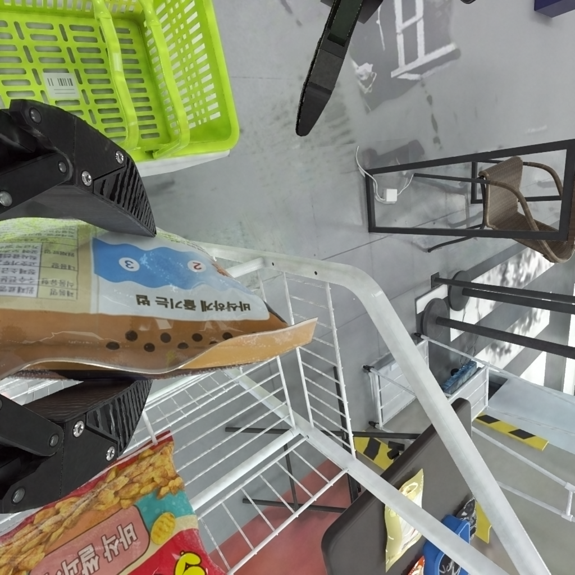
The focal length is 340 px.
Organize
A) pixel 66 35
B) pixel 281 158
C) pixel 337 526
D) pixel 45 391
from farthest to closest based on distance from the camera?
pixel 281 158, pixel 45 391, pixel 337 526, pixel 66 35

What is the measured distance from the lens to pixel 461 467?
0.851 feet

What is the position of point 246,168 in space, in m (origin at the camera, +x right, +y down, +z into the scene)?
(-0.167, -0.481, 1.358)

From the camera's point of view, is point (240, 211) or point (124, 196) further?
point (240, 211)

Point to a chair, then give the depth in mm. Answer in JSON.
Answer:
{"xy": [507, 187], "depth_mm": 1662}

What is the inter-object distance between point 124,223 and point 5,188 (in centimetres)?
6.8

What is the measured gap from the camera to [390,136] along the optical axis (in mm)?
1843

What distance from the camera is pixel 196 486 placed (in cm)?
144.7

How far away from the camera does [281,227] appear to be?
1503 mm

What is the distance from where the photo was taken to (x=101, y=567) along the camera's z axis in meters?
0.252

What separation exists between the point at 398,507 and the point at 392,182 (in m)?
1.840

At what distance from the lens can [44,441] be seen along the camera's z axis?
3.84 inches

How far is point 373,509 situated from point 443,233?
1131mm

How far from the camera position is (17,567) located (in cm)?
25.0

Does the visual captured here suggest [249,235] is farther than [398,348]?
Yes

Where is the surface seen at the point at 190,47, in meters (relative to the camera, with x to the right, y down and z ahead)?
(-0.138, -0.339, 0.474)

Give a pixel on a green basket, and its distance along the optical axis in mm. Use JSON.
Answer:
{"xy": [54, 87], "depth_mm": 487}

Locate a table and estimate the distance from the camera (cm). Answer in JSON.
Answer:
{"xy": [568, 191], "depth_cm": 112.1}

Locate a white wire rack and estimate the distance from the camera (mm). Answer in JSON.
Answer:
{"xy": [478, 474], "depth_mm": 251}

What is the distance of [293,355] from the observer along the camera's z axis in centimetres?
166.4

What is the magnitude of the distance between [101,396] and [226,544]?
6.200ft

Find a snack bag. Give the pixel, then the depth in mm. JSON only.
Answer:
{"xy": [146, 326], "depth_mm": 142}
